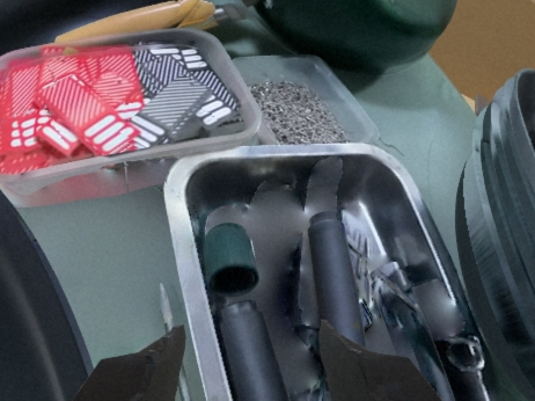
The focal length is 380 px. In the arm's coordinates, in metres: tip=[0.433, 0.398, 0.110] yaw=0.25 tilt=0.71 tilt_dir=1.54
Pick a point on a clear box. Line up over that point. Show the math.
Clear box: at (320, 74)
Going straight down, the gripper lands at: (209, 368)
Gap right in the image ≈ 0.097 m
Gap up in the image ≈ 0.272 m
Image right, in the arm's axes = (cos(yaw), sin(yaw)) = (cos(0.25), sin(0.25)) = (0.969, 0.247)
Image up, in the arm's axes = (-sin(yaw), cos(yaw)) = (-0.247, 0.969)
Move = gap right × image right + gap up × image up = 0.097 × (0.969, 0.247) + 0.272 × (-0.247, 0.969) = (0.027, 0.288) m
Goal = tip + move = (0.433, 0.398) + (0.027, 0.288) = (0.460, 0.686) m
Distance to move = √(0.027² + 0.288²) = 0.289 m
Lined up to begin with (within 0.02 m)? 0.289 ≥ 0.02, so no
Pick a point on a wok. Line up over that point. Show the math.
Wok: at (508, 347)
Going straight down, the gripper lands at: (209, 368)
Gap right in the image ≈ 0.189 m
Gap up in the image ≈ 0.002 m
Image right, in the arm's axes = (cos(yaw), sin(yaw)) = (cos(0.25), sin(0.25)) = (0.969, 0.247)
Image up, in the arm's axes = (-sin(yaw), cos(yaw)) = (-0.247, 0.969)
Move = gap right × image right + gap up × image up = 0.189 × (0.969, 0.247) + 0.002 × (-0.247, 0.969) = (0.183, 0.049) m
Goal = tip + move = (0.433, 0.398) + (0.183, 0.049) = (0.616, 0.447) m
Distance to move = √(0.183² + 0.049²) = 0.189 m
Lined up to begin with (within 0.02 m)? 0.189 ≥ 0.02, so no
